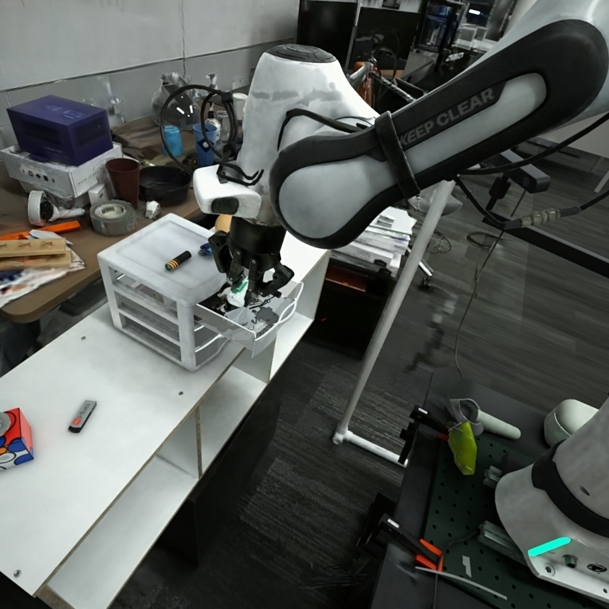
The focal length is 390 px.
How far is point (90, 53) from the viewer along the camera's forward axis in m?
1.411

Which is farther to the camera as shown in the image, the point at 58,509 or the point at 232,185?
the point at 58,509

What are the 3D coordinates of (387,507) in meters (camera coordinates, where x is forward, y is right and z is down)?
(1.328, 0.279, 0.684)

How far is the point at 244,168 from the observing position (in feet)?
1.444

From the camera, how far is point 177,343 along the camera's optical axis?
68.8 cm

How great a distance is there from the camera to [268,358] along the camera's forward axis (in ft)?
3.329

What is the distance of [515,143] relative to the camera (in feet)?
0.906

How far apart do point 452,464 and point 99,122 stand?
119.7cm

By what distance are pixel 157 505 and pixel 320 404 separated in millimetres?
956

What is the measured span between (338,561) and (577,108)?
4.620 feet

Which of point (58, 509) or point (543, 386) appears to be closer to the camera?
point (58, 509)

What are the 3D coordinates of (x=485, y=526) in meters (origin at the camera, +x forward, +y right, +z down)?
(0.625, 0.287, 0.352)

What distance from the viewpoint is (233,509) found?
1.346 meters

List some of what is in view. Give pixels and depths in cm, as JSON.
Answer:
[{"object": "long beige strip", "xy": [49, 248], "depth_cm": 94.6}, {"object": "purple box", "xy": [66, 128], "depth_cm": 98.5}, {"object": "dark red cup", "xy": [128, 189], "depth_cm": 113.4}]

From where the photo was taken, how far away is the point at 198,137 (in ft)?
4.542

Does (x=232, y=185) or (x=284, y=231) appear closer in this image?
(x=232, y=185)

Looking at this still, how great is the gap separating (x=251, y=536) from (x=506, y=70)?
4.652ft

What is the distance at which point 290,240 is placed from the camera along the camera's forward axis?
1.077 meters
